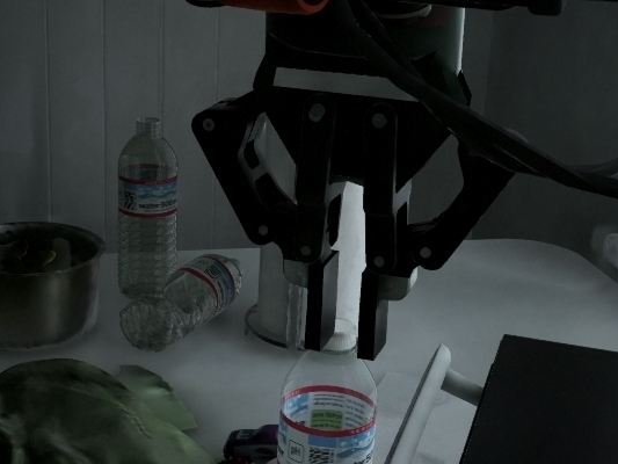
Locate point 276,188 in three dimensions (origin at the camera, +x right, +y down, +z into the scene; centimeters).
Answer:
(-1.3, -1.8, 49.0)

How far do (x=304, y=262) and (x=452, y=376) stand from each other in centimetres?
22.6

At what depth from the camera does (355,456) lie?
74.5 centimetres

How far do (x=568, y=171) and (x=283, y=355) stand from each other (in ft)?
2.800

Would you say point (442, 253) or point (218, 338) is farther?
point (218, 338)

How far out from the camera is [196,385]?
42.67 inches

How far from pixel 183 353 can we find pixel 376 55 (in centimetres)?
85.4

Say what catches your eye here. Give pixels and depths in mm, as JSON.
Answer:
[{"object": "water bottle", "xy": [142, 248], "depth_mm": 1233}, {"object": "paper towel holder", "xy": [253, 307], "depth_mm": 1222}]

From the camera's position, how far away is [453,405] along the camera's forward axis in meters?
1.054

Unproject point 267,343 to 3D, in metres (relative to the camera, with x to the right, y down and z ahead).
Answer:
(-0.042, 0.112, 1.177)

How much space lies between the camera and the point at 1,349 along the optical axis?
1135 millimetres

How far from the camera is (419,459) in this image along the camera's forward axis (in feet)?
3.117

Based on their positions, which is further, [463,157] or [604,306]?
[604,306]

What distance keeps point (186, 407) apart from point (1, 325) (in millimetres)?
213

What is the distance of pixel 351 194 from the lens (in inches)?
43.54

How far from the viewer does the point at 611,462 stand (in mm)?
579

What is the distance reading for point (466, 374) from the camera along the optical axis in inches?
44.67

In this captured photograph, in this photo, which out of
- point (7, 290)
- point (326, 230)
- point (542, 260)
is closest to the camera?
point (326, 230)
